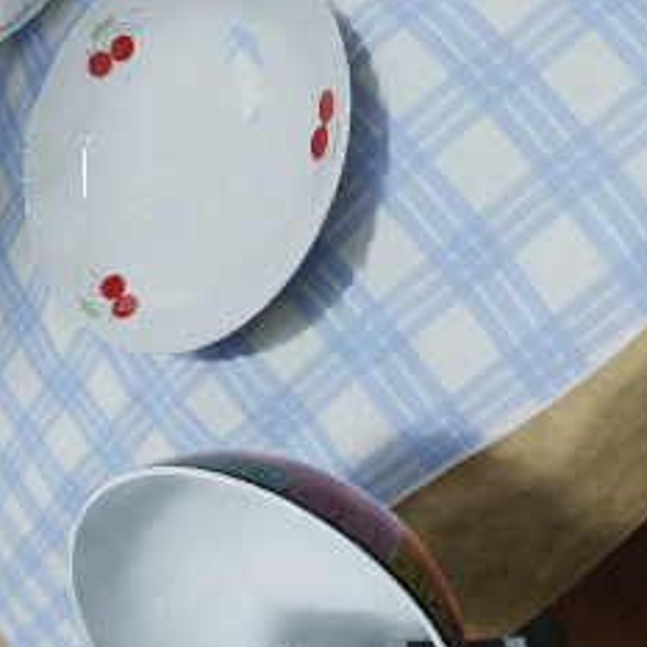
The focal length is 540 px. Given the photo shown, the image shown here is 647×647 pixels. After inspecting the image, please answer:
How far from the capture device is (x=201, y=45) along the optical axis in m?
0.241

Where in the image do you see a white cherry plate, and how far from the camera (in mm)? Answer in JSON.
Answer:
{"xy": [204, 198], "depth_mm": 248}

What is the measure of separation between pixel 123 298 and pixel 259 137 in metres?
0.103

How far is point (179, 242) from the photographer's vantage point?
25.6cm

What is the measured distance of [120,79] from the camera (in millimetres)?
261

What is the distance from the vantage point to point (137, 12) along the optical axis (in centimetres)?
24.1

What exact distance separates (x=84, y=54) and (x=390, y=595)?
289mm

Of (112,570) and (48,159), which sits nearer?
(112,570)

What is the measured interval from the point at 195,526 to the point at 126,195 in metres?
0.179

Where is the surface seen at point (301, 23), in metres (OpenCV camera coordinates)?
(-0.014, -0.127, 0.208)

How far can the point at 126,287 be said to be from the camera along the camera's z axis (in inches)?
10.41

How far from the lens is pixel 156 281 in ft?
0.854

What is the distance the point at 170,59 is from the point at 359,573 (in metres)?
0.246

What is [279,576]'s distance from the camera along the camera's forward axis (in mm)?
161

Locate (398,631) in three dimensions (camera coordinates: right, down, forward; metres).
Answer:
(0.019, 0.090, 0.141)

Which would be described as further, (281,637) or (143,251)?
(143,251)

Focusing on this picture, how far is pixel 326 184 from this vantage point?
20.3 cm
